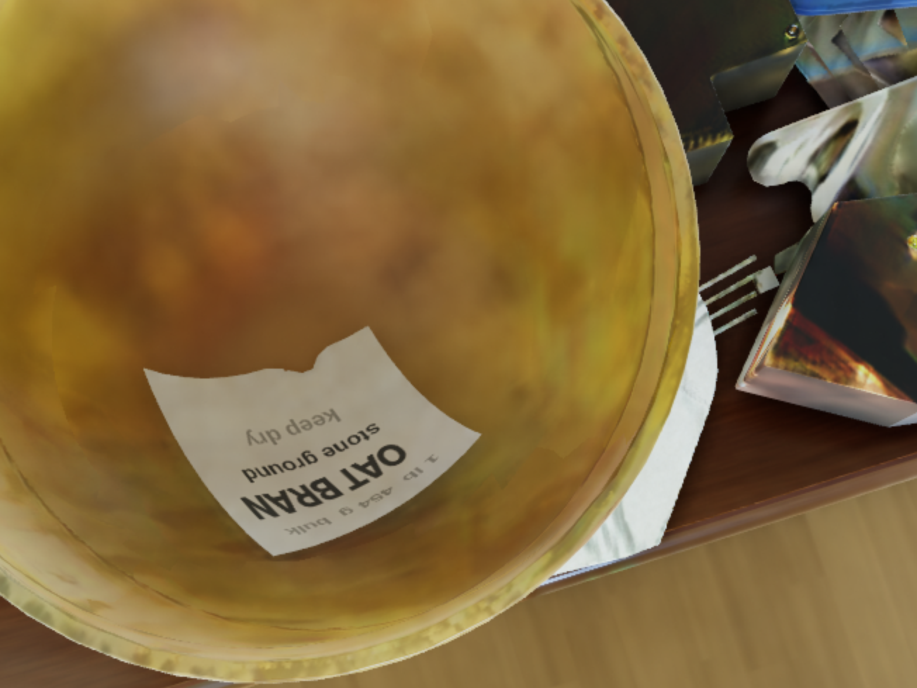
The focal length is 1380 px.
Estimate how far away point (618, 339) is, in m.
0.487
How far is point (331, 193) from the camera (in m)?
0.570
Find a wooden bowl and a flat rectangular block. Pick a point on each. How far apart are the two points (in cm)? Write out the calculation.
Wooden bowl: at (231, 370), depth: about 57.2 cm
Flat rectangular block: at (885, 269), depth: about 52.6 cm
Gap in the image plane: about 25.6 cm
Depth gap = 57.2 - 52.6 = 4.6 cm
Straight-line distance = sqrt(gap in the image plane^2 + depth gap^2) = sqrt(25.6^2 + 4.6^2) = 26.0 cm
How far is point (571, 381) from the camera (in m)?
0.509
